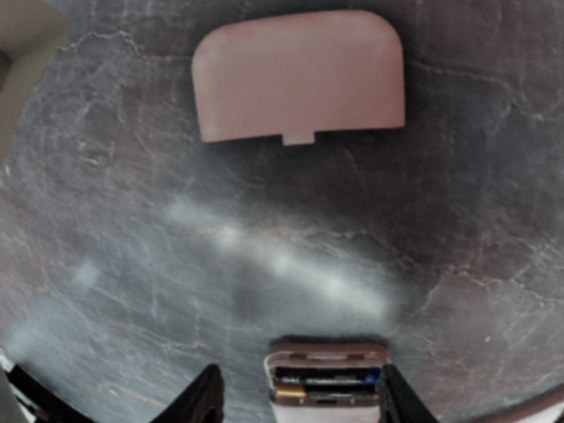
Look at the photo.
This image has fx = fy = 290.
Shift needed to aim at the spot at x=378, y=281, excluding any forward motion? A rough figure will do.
Shift it 0.03 meters right and 0.03 meters up.
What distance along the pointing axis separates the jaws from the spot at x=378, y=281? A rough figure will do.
Roughly 0.02 meters.
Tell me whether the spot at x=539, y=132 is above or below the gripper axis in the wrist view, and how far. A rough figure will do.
0.09 meters up in the wrist view.
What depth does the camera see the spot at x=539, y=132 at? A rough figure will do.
Approximately 0.07 meters.
